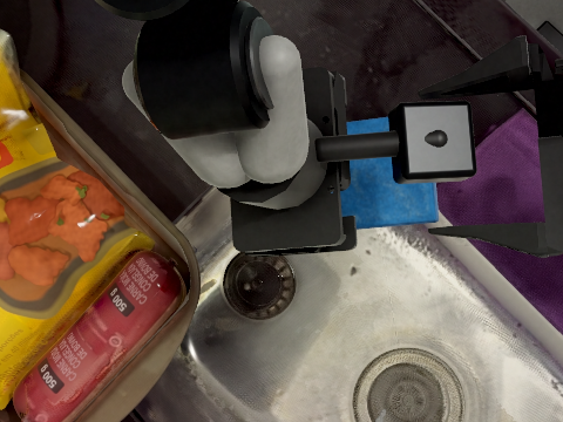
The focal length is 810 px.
**what is distance of the black sink strainer plug at (266,276) to the camera**
35.3 in.

**Which one's further back, the spot at (467,278) or the spot at (516,175)?**
The spot at (467,278).

**Of the spot at (161,293) and the spot at (454,115), which has the smaller depth?**
The spot at (454,115).

**In this picture, how far from the camera is the spot at (243,273)?**
35.5 in.

**Tell me how far into the scene the spot at (133,388) sits, measured from the camera.**
27.1 in.

**What's the camera depth reading for the spot at (557,167)?**
19.1 in.

